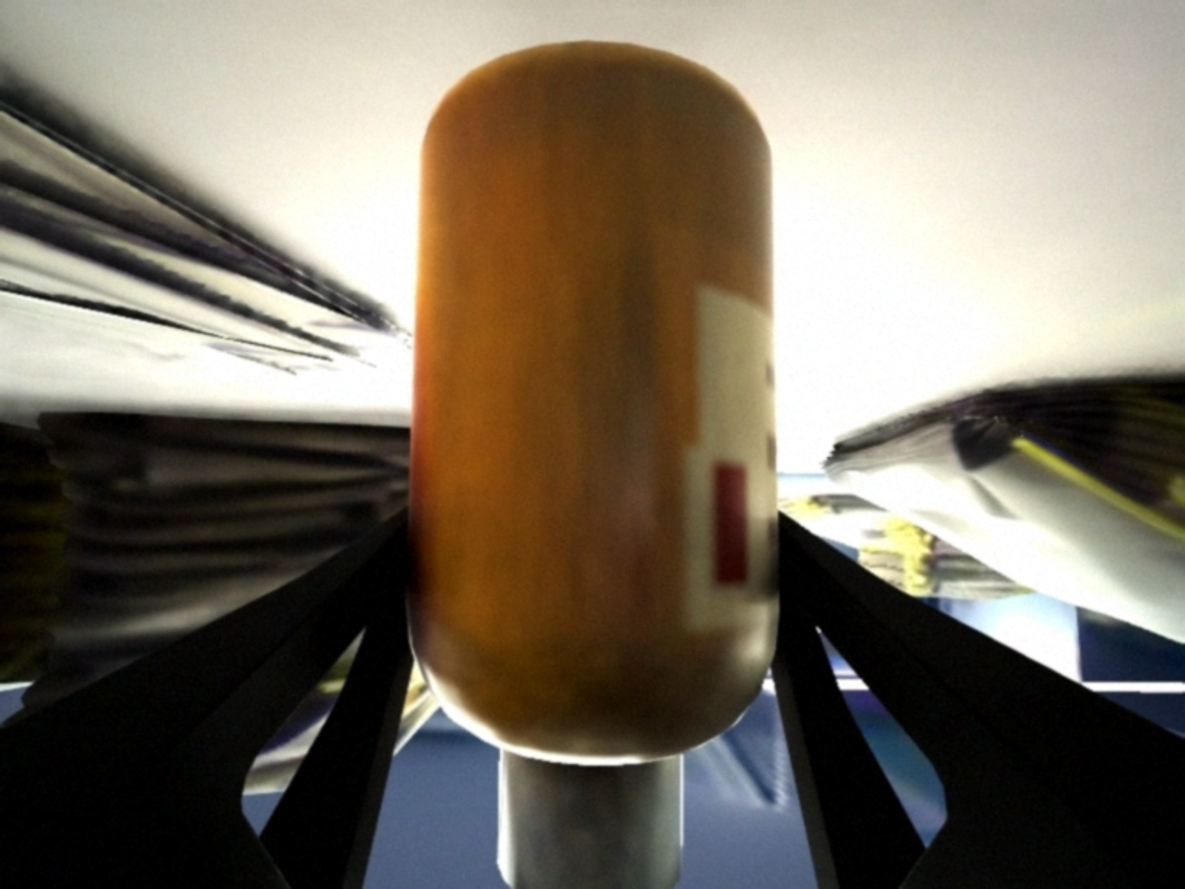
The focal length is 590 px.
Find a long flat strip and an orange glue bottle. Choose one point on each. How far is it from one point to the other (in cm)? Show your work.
Long flat strip: pixel (150, 298), depth ~ 23.5 cm
Orange glue bottle: pixel (647, 246), depth ~ 8.2 cm
Offset in the image plane ~ 18.5 cm
Depth offset = 23.5 - 8.2 = 15.3 cm
Distance = sqrt(offset in the image plane**2 + depth offset**2) = sqrt(18.5**2 + 15.3**2) = 24.0 cm
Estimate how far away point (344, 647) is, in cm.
8.0
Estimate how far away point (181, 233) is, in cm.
21.8
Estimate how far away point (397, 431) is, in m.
0.73
